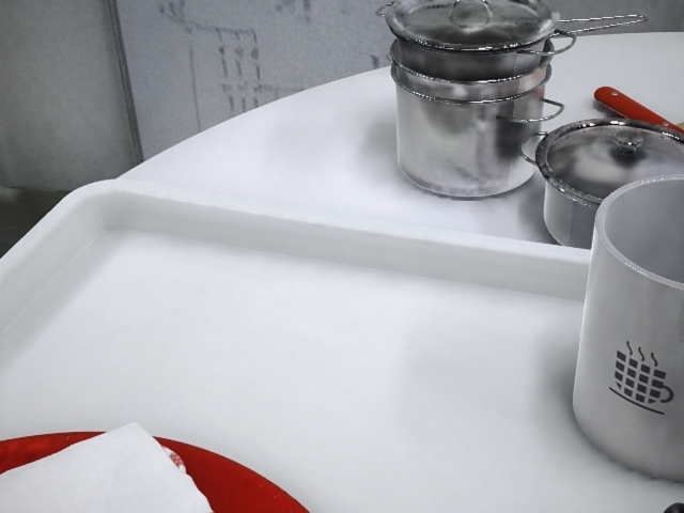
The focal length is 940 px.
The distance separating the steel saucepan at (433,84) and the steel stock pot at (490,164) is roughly 2.3 in.
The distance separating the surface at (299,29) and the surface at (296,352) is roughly 45.4 in.
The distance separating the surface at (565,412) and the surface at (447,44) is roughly 8.3 in.
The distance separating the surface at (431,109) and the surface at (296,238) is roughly 4.3 in.
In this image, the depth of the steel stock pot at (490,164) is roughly 21.6 in.
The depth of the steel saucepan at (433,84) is 20.7 in.
